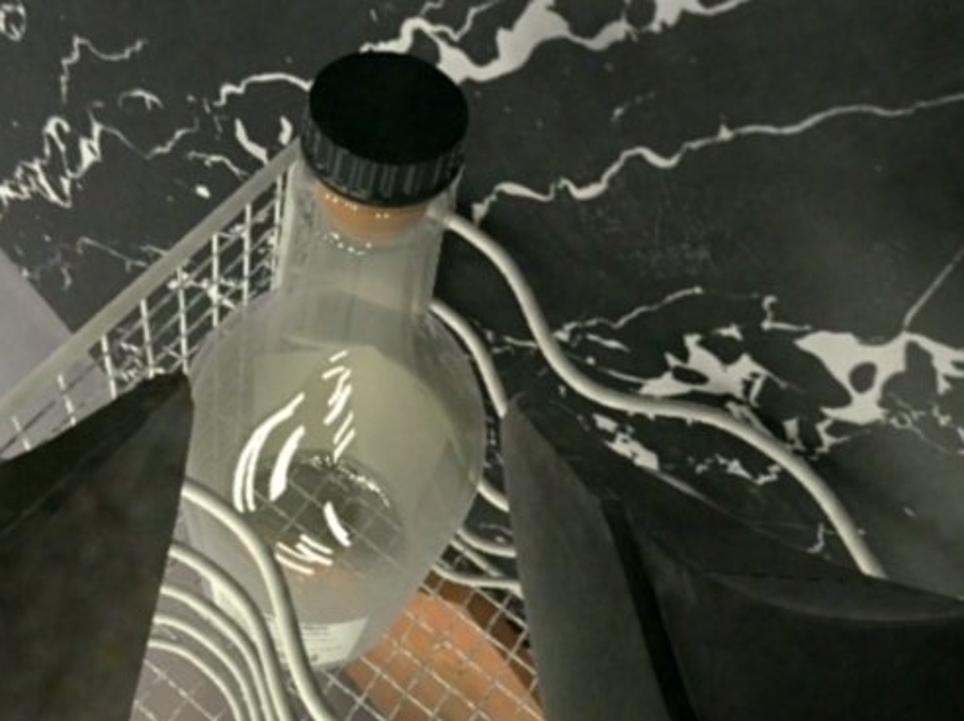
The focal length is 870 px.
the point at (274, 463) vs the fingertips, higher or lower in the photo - lower
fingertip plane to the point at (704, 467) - 4.2 cm
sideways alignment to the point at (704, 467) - right 9.5 cm
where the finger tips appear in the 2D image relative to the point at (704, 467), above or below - above
